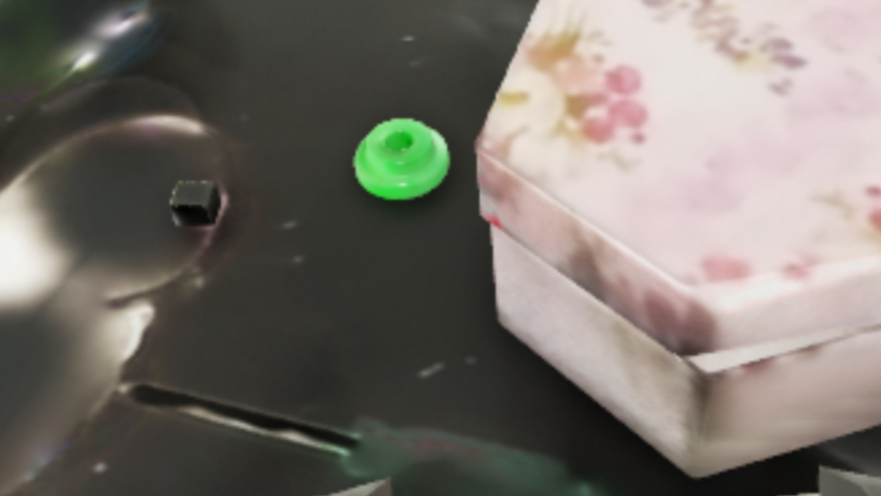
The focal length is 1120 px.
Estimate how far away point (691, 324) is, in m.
0.268
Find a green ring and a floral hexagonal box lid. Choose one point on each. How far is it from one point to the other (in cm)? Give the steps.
Green ring: at (405, 171), depth ~ 38.1 cm
Floral hexagonal box lid: at (801, 109), depth ~ 30.4 cm
Difference in the image plane ~ 11.7 cm
Depth difference = 38.1 - 30.4 = 7.7 cm
Straight-line distance = sqrt(difference in the image plane**2 + depth difference**2) = sqrt(11.7**2 + 7.7**2) = 14.0 cm
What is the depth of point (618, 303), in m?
0.284
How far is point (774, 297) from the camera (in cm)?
26.7
